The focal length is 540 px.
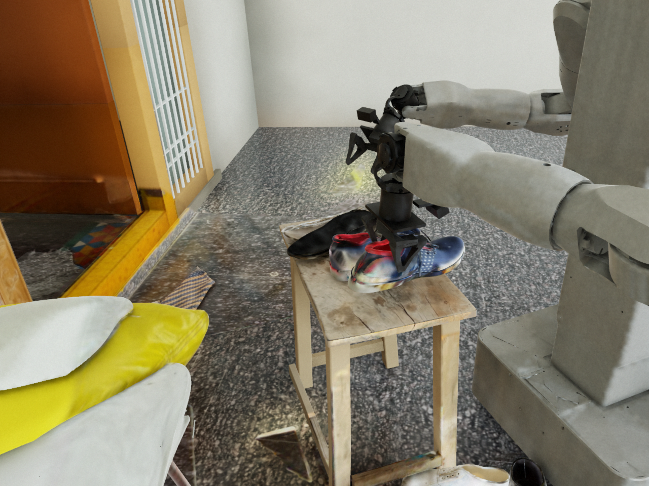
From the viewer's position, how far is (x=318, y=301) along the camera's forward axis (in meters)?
1.074

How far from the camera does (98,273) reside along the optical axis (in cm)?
192.9

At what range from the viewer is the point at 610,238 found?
0.583 meters

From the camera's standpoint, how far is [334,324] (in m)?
1.007

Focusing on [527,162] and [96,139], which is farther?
[96,139]

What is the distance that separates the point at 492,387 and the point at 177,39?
203.1cm

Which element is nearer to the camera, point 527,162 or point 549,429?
point 527,162

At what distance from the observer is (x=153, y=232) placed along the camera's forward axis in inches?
88.73

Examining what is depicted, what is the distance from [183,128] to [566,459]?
2095 millimetres

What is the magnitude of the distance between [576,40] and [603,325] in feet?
1.891

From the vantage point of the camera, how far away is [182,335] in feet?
2.792

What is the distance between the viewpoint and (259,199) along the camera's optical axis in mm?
2744

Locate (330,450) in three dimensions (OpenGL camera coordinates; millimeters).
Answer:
(13, -449, -1166)

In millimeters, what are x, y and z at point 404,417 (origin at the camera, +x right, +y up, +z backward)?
(217, -476, -1469)

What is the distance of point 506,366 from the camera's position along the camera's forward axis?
4.211ft

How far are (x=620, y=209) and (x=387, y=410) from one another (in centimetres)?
105.4

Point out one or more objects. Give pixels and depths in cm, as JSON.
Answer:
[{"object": "blue sneaker", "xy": [426, 261], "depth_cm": 101.0}]

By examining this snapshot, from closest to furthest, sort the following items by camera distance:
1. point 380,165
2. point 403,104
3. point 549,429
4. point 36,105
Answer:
point 380,165 → point 549,429 → point 403,104 → point 36,105
